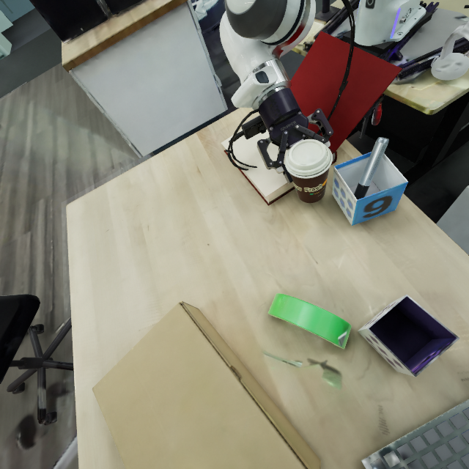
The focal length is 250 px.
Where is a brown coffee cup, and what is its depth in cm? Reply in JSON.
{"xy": [303, 185], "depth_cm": 50.4}
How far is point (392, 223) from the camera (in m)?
0.506
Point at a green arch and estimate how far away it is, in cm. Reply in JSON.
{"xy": [313, 316], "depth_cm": 40.8}
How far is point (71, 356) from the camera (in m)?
1.577
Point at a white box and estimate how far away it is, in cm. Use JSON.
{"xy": [411, 338], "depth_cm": 41.3}
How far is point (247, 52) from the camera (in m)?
0.477
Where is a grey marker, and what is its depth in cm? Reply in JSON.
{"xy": [379, 143], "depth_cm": 45.8}
